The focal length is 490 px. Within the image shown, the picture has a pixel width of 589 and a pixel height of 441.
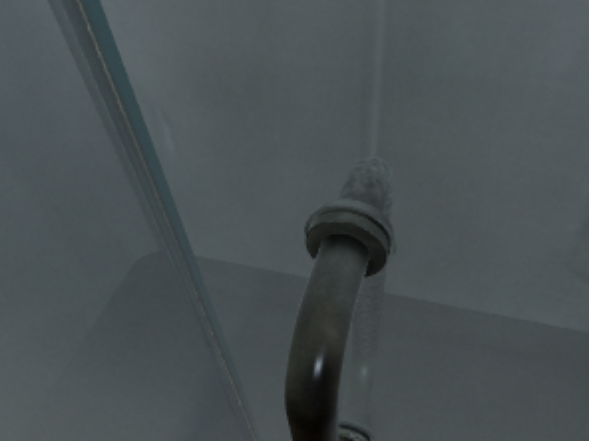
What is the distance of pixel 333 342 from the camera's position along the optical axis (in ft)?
0.51

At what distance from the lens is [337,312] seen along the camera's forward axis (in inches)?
6.21

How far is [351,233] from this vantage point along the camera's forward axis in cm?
17.6

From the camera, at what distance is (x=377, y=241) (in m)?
0.17
